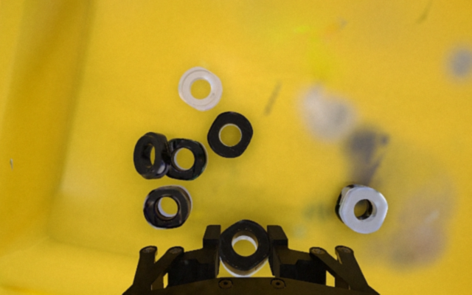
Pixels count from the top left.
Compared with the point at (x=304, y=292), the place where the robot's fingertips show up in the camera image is higher.
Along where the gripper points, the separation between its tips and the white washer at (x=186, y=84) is 1.2 cm.
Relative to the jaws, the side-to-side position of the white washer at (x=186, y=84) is 3.5 cm left.
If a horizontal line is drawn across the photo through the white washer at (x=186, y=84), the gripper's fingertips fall below it.
